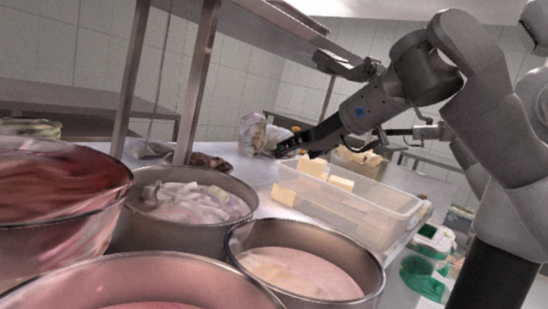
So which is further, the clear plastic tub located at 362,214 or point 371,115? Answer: The clear plastic tub located at 362,214.
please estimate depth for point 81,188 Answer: 0.301 m.
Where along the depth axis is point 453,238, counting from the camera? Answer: 1.434 m.
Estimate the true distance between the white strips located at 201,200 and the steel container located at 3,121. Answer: 0.576 m.
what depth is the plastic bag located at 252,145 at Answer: 1.271 m.
